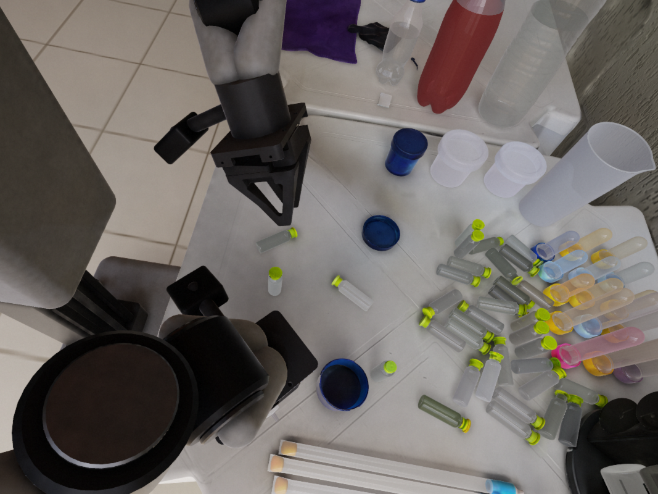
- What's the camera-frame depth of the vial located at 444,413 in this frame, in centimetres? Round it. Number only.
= 46
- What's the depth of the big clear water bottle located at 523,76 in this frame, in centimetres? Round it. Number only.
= 65
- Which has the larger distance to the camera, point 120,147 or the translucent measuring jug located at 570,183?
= point 120,147
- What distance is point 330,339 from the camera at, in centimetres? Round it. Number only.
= 50
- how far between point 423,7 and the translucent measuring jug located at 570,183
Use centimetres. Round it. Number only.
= 67
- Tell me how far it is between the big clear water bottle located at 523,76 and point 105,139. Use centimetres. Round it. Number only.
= 149
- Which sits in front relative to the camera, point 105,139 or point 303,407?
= point 303,407
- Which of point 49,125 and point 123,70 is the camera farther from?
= point 123,70
